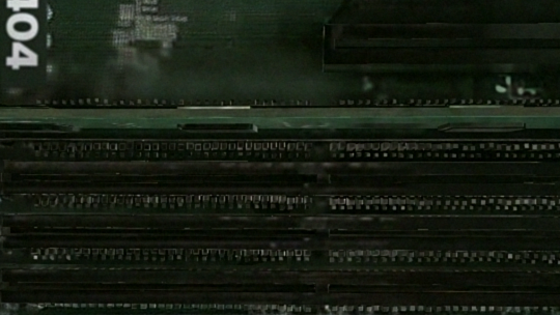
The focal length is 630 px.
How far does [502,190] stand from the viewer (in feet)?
0.391

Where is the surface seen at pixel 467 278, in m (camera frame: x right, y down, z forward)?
(0.035, 0.023, 0.119)

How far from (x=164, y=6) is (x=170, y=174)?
3.4 cm

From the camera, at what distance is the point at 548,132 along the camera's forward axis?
119 millimetres

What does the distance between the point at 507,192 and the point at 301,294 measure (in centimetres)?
4.4

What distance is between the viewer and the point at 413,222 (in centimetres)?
12.0

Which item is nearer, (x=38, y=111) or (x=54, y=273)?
(x=38, y=111)

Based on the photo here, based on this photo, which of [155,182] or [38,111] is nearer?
[38,111]

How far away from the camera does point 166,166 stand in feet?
0.400

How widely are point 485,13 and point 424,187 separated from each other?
3.8 centimetres

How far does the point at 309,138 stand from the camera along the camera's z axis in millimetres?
121

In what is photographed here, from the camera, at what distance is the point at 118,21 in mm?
130

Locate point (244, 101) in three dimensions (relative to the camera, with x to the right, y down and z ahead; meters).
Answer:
(-0.007, -0.011, 0.128)

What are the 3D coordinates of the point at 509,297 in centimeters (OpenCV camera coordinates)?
(4.3, 2.7, 11.9)

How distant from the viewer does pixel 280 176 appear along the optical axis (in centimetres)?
12.6

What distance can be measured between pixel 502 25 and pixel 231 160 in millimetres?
58

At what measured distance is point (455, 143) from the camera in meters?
0.126

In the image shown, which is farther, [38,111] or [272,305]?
[272,305]

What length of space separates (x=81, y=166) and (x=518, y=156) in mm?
86

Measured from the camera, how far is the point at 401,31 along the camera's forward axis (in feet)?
0.385

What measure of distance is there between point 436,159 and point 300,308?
4.0 cm
